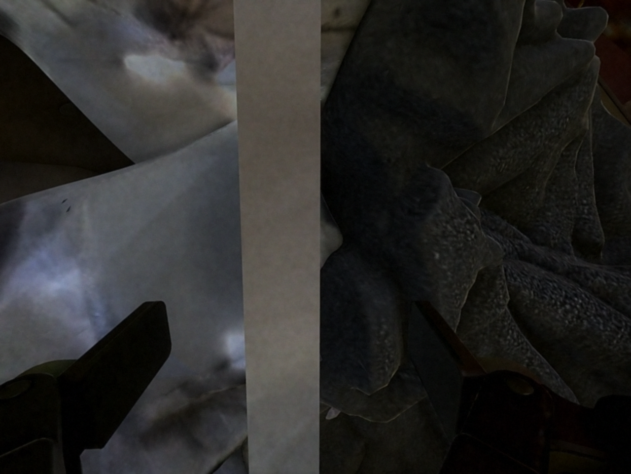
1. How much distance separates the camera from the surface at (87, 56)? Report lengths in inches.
Somewhere near 7.0 inches.
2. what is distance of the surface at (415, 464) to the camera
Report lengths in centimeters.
31.3 centimeters from the camera.
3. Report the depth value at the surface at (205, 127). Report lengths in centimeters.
The depth is 21.5 centimeters.
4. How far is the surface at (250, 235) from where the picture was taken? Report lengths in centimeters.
10.0 centimeters from the camera.
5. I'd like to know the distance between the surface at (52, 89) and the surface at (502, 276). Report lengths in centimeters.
Close to 39.2 centimeters.
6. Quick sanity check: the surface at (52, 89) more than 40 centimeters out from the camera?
No
